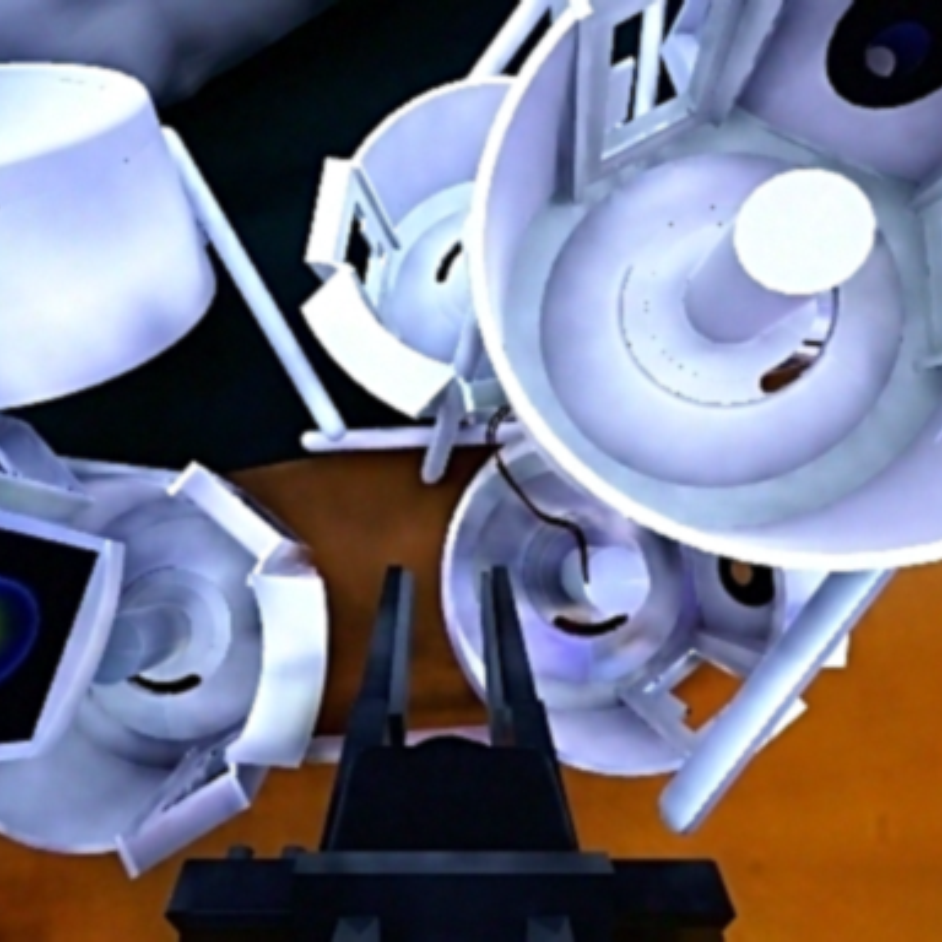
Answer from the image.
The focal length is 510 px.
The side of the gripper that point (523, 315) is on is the right.
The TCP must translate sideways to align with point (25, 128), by 120 mm to the left.
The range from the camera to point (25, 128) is 144 mm.
